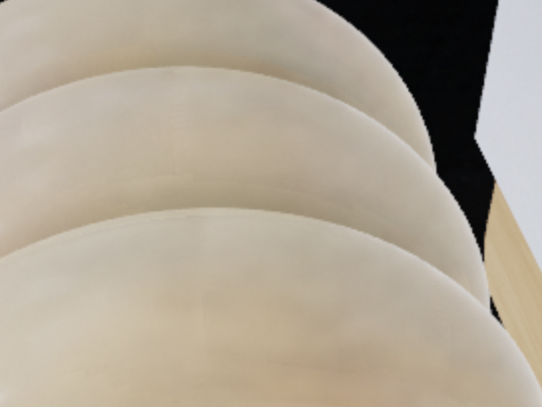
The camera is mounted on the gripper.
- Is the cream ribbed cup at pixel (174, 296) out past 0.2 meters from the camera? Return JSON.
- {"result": false}
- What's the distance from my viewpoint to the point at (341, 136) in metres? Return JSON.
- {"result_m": 0.16}
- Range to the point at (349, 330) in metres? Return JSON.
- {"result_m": 0.13}
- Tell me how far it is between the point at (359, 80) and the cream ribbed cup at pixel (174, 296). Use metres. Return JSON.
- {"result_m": 0.07}
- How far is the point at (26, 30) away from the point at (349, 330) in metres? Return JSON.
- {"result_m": 0.08}
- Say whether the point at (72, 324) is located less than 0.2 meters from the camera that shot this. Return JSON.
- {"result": true}
